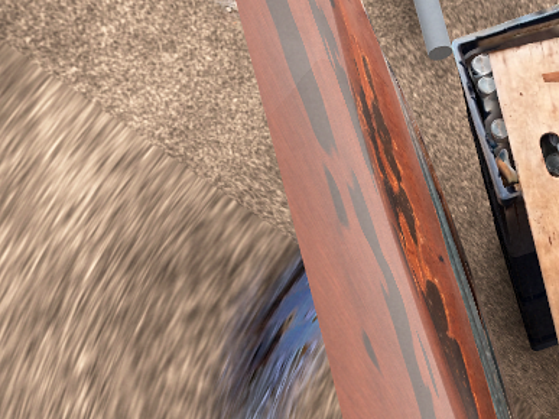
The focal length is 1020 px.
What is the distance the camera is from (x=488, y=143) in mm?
1935

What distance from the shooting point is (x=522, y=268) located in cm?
220.3

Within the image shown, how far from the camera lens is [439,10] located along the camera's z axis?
3071mm

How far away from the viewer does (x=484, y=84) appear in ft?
6.652

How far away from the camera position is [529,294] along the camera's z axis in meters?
2.332

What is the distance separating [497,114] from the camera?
2.009m

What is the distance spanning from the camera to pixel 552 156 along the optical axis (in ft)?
6.280

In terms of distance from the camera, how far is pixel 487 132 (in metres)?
2.007

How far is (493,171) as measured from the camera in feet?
6.253
